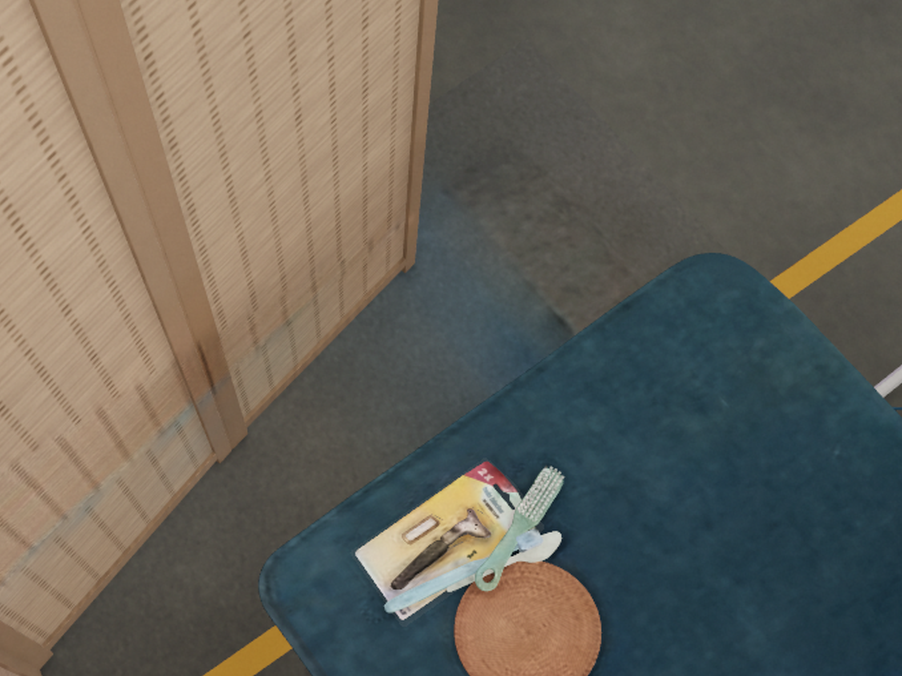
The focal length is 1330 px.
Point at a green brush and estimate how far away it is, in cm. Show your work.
Location: (526, 520)
Opposite edges: (478, 588), (557, 470)
Size in the image = sqrt((557 - 478)**2 + (588 - 470)**2) = 142 px
True size ~ 16.6 cm
Depth = focal length * true size / size in the image = 1330 * 16.6 / 142 = 155.5 cm
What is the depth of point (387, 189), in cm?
206.0
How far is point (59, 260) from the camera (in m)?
1.365
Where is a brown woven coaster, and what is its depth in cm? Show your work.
Location: (546, 630)
Opposite edges: (463, 666), (594, 602)
Size in the image = sqrt((594 - 463)**2 + (666 - 602)**2) = 146 px
True size ~ 16.0 cm
Depth = focal length * true size / size in the image = 1330 * 16.0 / 146 = 145.8 cm
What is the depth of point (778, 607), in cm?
144.5
